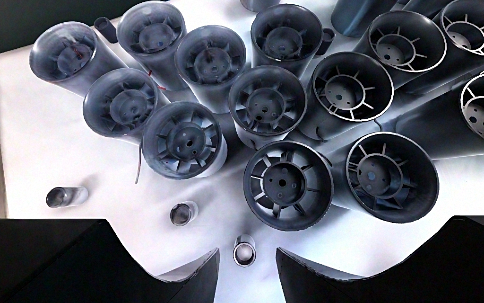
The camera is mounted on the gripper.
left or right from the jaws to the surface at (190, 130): left
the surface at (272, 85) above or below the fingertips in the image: above
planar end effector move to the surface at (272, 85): 0.022 m to the right / 0.114 m up
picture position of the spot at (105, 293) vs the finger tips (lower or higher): lower
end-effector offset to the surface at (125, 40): 0.103 m to the left / 0.150 m up / 0.066 m forward
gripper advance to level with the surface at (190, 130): 0.037 m
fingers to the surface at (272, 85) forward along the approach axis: 0.055 m
